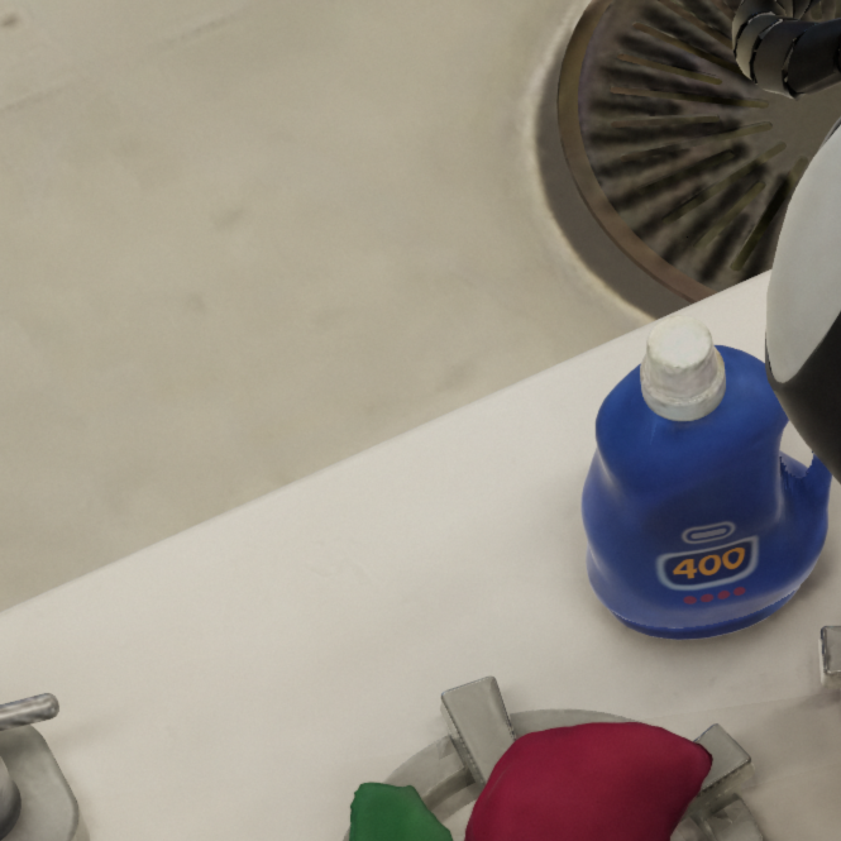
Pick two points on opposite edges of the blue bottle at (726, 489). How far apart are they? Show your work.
Real size: about 7.5 cm
Endpoints: (580, 503), (831, 480)
Apparent size = sqrt((831 - 580)^2 + (503 - 480)^2) = 252 px
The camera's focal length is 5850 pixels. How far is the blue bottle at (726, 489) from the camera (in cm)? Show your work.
Depth = focal length * real size / apparent size = 5850 * 7.5 / 252 = 174.1 cm
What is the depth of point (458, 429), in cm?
181.5
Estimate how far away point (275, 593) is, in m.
1.785
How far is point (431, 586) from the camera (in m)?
1.784
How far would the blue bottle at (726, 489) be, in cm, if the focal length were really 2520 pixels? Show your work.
Depth = focal length * real size / apparent size = 2520 * 7.5 / 252 = 75.0 cm
